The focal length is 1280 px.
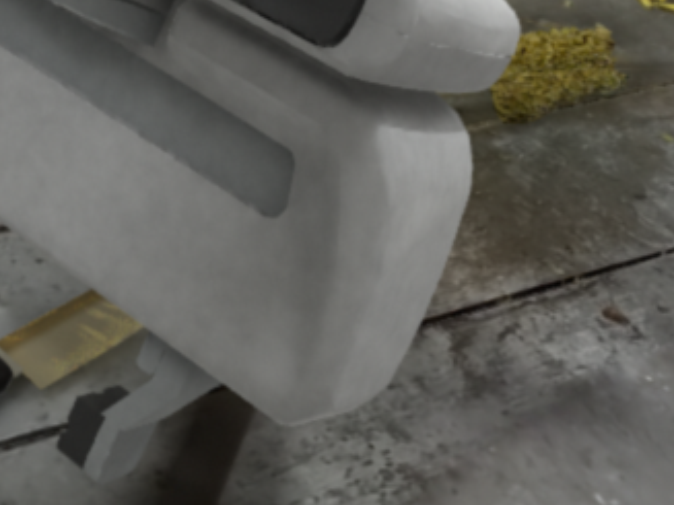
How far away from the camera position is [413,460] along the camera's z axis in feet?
1.23

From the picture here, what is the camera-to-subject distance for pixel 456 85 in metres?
0.27

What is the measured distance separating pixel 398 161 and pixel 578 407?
0.562 ft

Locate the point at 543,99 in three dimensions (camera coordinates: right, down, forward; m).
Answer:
(0.082, -0.061, 0.521)

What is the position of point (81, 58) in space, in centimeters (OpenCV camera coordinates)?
(-5.9, -4.5, 29.5)

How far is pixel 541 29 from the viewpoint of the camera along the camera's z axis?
573 millimetres

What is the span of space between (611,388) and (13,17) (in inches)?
8.65

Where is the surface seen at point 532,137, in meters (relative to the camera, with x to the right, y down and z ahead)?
(0.077, -0.045, 0.509)

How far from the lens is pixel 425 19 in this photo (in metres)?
0.24

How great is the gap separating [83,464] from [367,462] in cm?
9.2

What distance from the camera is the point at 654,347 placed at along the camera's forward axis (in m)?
0.43

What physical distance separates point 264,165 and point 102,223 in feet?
0.14

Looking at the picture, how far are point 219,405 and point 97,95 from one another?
0.384ft

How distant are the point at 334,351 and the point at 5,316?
15.7cm

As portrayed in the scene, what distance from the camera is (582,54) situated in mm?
557

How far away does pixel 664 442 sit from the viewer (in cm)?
39.8

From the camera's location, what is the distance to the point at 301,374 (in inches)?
10.63

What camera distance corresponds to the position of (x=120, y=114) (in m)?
0.29
